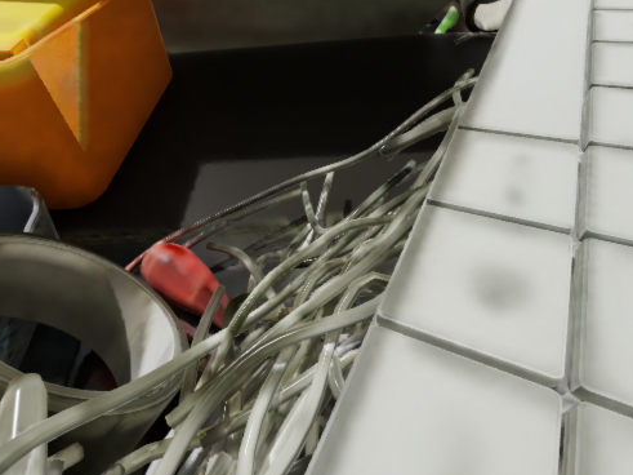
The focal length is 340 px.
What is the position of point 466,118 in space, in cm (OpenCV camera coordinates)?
(2.4, -1.9, 5.4)

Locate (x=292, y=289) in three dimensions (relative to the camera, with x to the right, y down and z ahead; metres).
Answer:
(-0.005, 0.009, 0.063)

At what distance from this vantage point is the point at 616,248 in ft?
0.118

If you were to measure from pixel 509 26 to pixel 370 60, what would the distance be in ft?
0.347

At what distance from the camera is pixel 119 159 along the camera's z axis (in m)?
0.119

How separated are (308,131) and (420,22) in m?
0.123

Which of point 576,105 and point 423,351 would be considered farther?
point 576,105

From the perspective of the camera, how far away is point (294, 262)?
0.200ft

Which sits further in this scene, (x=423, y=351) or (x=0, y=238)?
(x=0, y=238)

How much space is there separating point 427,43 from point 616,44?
0.137m

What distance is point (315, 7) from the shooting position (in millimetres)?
176

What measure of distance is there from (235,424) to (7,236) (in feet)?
0.175

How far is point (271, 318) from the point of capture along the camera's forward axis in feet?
0.216

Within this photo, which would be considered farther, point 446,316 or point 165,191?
point 165,191

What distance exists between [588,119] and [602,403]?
4.1cm

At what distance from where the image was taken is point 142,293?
0.249 feet

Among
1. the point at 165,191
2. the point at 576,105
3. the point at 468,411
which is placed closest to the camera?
the point at 468,411

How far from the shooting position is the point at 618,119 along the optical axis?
0.161 feet

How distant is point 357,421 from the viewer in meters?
0.029

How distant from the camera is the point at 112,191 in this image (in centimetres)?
11.4

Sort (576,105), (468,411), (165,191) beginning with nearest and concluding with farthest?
(468,411) → (576,105) → (165,191)

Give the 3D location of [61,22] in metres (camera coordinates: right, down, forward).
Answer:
(-0.076, -0.064, 0.096)

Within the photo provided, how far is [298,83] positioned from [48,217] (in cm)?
11.3
